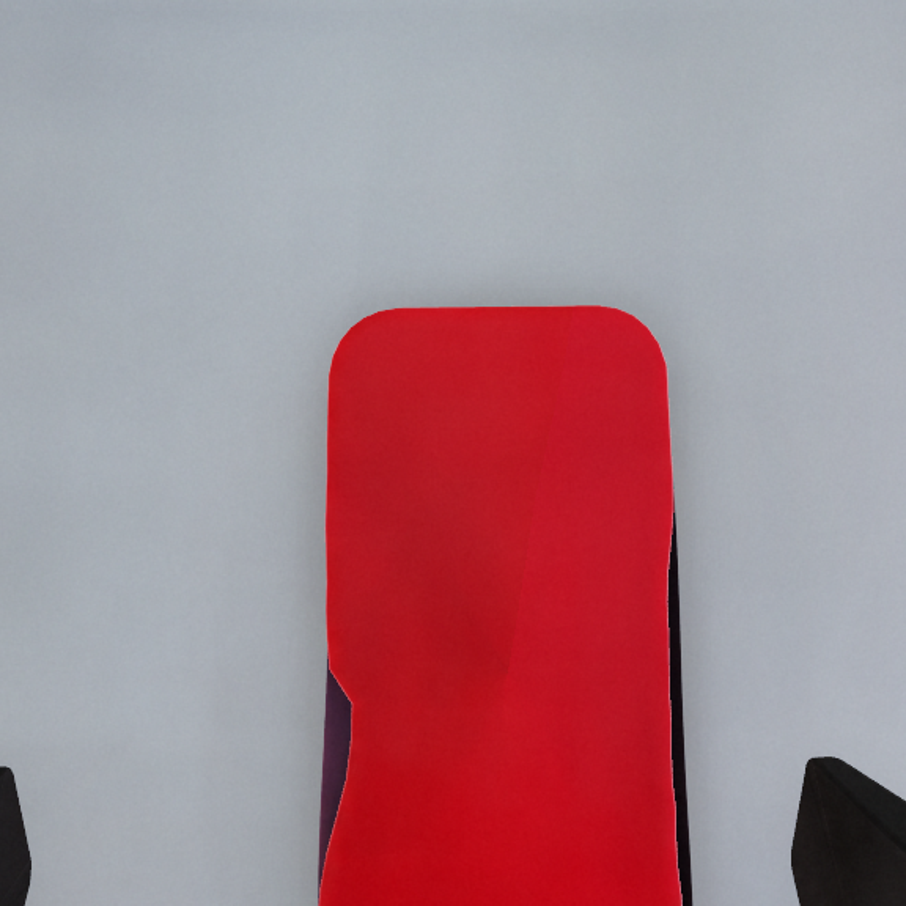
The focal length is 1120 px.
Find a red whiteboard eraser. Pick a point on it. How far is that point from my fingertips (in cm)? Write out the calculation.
Where the fingertips would meet: at (414, 810), depth ~ 11.2 cm
Red whiteboard eraser: at (474, 724), depth ~ 14.8 cm
Forward = object depth - fingertip depth = 14.8 - 11.2 = 3.6 cm
Right of the fingertips ~ 0.6 cm
Down from the fingertips ~ 0.0 cm
Straight-line distance = sqrt(forward**2 + right**2 + down**2) = sqrt(3.6**2 + 0.6**2 + 0.0**2) = 3.6 cm
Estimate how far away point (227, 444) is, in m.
0.179
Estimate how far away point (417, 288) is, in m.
0.186
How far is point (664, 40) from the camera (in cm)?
19.7
